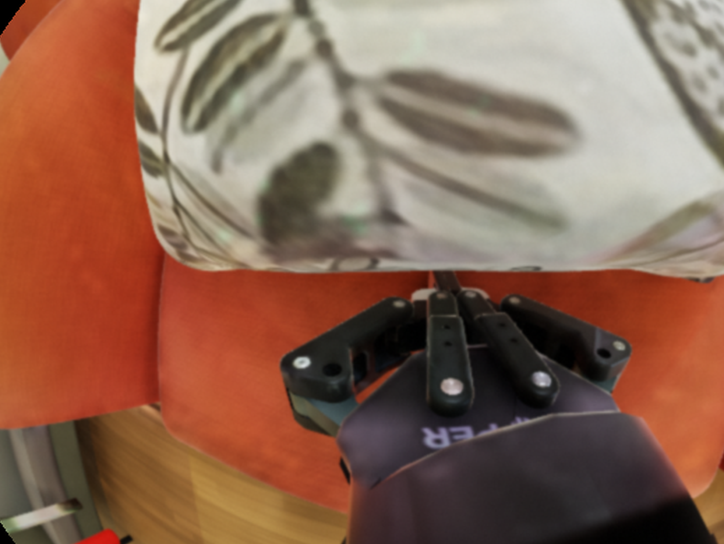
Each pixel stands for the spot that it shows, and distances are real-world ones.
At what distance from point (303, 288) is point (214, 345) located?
9.0 cm

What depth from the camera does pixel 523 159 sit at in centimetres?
5.7

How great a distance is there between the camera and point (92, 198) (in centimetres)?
17.9

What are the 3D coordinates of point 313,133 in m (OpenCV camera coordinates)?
(-0.011, -0.031, 0.065)

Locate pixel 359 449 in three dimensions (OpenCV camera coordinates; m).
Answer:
(-0.001, 0.041, 0.063)

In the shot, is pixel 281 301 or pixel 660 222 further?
pixel 281 301

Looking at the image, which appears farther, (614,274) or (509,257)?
(614,274)

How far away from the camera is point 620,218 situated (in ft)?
0.197

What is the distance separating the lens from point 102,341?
19.2cm

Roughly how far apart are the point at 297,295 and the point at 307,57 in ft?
0.510

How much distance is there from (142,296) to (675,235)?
34.9 centimetres

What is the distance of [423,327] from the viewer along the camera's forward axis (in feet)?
0.395

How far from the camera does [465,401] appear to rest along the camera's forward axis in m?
0.067

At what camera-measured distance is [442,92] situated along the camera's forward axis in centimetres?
5.3

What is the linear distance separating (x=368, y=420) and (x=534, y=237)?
6.4 cm

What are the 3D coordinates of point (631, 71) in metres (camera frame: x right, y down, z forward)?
(0.055, -0.043, 0.037)

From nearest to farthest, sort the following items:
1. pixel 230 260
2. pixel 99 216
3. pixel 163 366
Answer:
pixel 230 260 → pixel 99 216 → pixel 163 366

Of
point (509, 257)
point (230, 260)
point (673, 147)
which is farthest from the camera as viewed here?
point (230, 260)

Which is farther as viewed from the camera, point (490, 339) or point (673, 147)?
point (490, 339)

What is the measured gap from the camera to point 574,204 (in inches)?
2.39

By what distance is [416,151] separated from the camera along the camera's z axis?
0.062 metres

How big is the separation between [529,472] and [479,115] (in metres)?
0.063

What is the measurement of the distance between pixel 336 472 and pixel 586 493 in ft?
0.630
